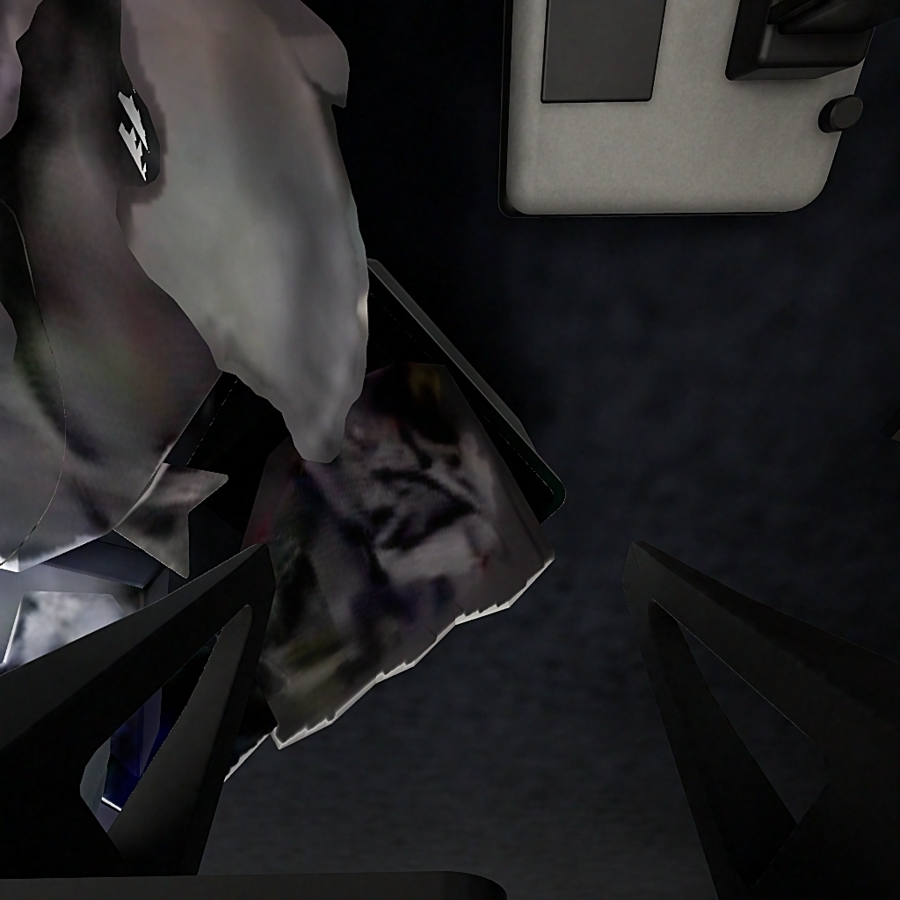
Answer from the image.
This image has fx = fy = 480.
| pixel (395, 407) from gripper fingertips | 0.422 m |
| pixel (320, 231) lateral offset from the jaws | left: 0.064 m |
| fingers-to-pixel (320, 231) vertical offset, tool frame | up: 0.064 m |
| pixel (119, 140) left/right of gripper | left |
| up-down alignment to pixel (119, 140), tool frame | up: 0.103 m |
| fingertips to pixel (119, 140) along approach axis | 0.172 m |
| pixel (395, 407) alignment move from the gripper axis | left: 0.054 m, down: 0.131 m |
